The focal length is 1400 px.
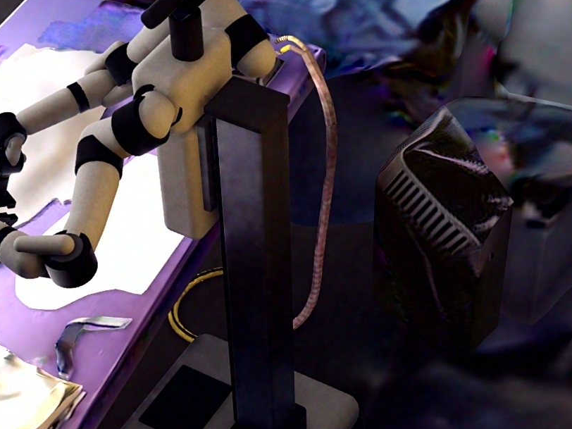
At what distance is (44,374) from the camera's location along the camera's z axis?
9.073 ft

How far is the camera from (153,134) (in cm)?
251.4

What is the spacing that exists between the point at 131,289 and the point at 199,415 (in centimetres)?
54.8

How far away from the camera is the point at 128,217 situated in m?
3.092

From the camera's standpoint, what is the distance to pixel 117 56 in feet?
9.373

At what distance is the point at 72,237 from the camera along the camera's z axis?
2.438 metres

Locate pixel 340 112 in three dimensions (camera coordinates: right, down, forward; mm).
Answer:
(149, -279, 3837)

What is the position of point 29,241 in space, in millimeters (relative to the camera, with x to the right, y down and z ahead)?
(-443, 48, 2423)

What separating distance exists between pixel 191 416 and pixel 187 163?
90.0 cm

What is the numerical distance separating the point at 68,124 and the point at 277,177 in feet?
2.500

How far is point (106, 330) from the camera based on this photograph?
285.5 cm

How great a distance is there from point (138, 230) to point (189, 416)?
0.546m

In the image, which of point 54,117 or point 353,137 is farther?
point 353,137

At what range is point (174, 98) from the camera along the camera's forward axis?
255.2 centimetres

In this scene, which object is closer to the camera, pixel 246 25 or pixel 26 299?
pixel 246 25

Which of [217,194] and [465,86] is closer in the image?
[217,194]

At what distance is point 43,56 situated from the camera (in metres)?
3.460
